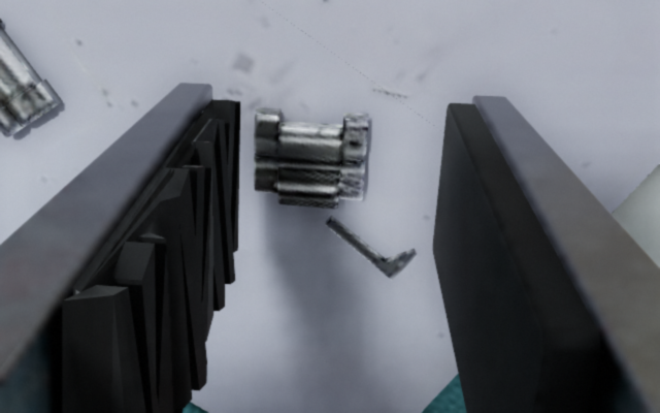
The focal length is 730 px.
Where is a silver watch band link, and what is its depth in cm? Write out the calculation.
Pixel: (336, 162)
Opposite edges: (253, 156), (364, 162)
Span in pixels = √((364 - 253)² + (162 - 156)²) = 111 px
Real span ≈ 1.8 cm
Distance from the camera = focal length × real span / span in pixels = 730 × 1.8 / 111 = 11.8 cm
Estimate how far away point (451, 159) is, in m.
0.077
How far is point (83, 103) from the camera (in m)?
0.114
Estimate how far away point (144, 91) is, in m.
0.113
